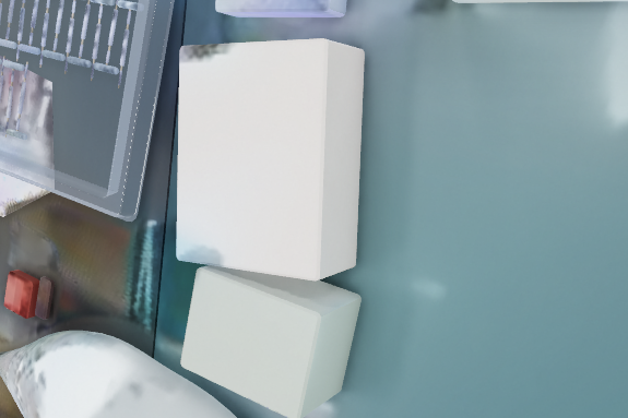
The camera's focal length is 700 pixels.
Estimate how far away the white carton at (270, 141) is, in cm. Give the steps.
Actual span ≈ 16.9 cm
Edge pixels: (268, 273), (272, 41)
Apparent span = √((272 − 268)² + (273 − 41)²) = 232 px
Depth = focal length × actual span ÷ apparent span = 700 × 16.9 ÷ 232 = 51.0 cm
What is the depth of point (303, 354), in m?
0.50
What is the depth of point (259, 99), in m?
0.51
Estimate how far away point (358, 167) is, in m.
0.54
